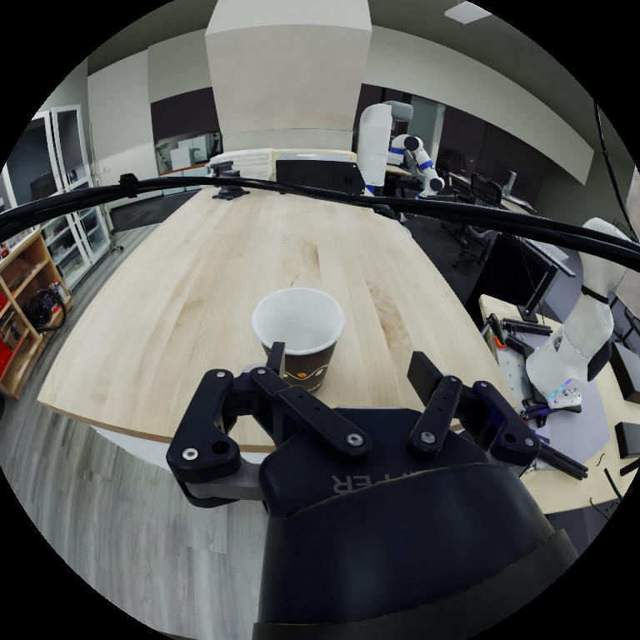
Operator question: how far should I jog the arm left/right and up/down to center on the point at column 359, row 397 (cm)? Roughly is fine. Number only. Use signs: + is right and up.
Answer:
(3, -11)
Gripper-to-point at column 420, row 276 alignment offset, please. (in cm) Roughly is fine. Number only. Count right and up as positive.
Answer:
(21, 1)
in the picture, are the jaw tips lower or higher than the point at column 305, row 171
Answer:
Lower.
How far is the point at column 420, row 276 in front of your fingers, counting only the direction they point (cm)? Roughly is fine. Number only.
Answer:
33
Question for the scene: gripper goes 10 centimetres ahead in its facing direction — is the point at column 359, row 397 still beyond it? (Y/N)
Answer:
N.
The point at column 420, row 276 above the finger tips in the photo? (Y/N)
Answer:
Y.
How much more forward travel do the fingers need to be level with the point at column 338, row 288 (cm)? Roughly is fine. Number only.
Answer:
28
